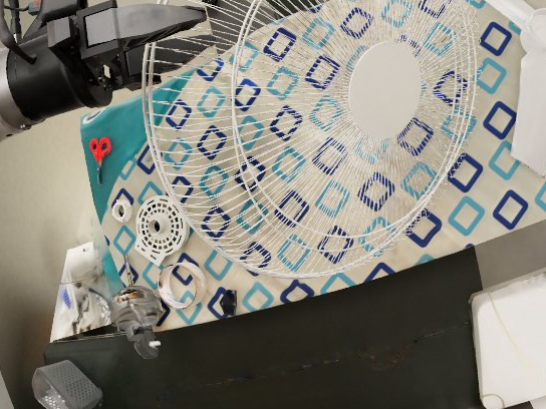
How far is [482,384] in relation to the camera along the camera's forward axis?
0.643m

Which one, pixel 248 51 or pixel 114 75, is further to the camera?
pixel 248 51

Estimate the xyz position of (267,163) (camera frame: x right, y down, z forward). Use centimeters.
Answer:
(-0.9, -6.7, 69.1)

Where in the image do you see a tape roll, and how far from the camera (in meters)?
(165,292), 0.732 meters

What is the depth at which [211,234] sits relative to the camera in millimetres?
724

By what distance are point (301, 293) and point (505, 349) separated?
1.234 feet

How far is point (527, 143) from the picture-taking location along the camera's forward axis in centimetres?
53.6

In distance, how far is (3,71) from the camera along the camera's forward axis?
0.912 ft

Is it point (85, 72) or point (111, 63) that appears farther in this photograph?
point (111, 63)

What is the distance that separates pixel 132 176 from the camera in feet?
2.567

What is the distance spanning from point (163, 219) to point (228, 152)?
169 mm

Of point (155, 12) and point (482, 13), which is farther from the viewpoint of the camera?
point (482, 13)

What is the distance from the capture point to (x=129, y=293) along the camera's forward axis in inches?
27.60

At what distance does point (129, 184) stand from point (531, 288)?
2.489 feet

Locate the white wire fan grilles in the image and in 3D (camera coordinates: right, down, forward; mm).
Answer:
(371, 86), at (96, -113, 388)

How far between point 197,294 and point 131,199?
0.231m

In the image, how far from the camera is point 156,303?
71.7cm

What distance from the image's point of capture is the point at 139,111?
30.75 inches

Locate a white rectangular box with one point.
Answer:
[530,352]

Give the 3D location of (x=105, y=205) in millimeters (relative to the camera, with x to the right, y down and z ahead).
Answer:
(-336, 5, 805)

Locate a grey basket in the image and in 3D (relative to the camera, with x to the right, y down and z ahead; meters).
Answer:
(64, 397), at (-0.511, 0.488, 0.886)

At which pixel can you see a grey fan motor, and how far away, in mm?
(137, 317), 684 mm
